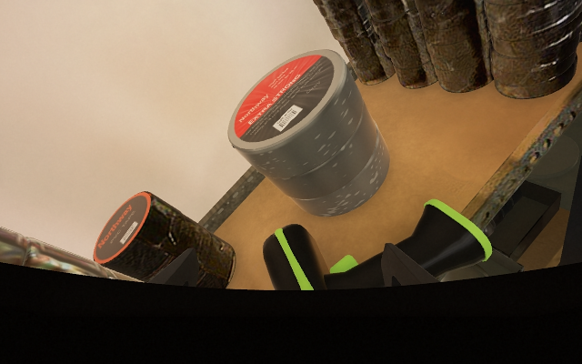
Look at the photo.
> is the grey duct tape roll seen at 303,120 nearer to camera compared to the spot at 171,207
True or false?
true
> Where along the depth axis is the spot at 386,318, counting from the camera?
It's 2.5 cm away.
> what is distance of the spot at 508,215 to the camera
About 72.3 cm.
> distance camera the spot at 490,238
I'd estimate 71.5 cm.
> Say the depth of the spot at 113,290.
Roughly 1.7 cm.
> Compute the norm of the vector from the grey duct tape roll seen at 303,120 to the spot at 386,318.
25.1 cm or so.
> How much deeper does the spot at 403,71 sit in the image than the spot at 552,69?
Roughly 11.6 cm.
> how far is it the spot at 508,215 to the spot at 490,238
About 7.7 cm apart.
